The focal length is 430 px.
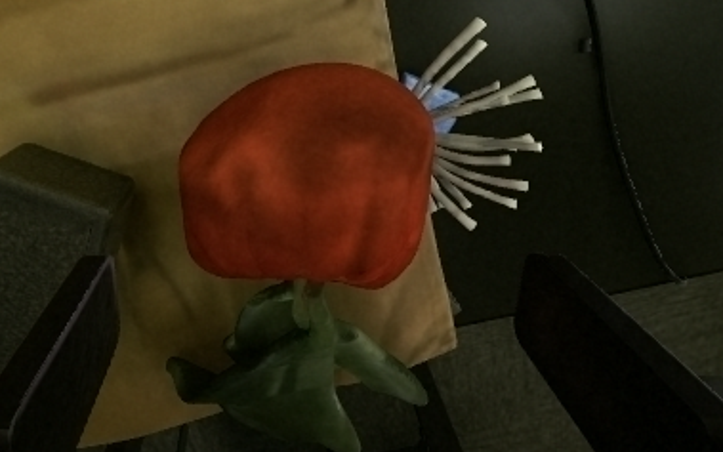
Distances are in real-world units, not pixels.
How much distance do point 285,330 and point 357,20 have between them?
5.28 inches

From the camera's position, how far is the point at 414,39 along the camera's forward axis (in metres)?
0.41

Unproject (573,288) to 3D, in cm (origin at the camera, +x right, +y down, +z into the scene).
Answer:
(3.4, 0.8, 9.0)

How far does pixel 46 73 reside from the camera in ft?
0.43

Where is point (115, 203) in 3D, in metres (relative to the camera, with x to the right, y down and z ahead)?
(-0.091, -0.009, 0.141)

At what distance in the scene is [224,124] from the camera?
0.370 ft

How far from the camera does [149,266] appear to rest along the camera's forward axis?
0.611ft

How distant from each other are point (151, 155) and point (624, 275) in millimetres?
611

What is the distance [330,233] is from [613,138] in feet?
1.62

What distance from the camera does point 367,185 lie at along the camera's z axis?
10.2cm

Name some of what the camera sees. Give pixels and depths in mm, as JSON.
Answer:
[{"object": "red turnip plushie", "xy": [329, 172], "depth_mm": 100}]

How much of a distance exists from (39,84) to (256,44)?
8.6 centimetres

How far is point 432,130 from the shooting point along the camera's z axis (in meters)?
0.12

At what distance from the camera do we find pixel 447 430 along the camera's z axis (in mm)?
695

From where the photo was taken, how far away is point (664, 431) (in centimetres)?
7.7
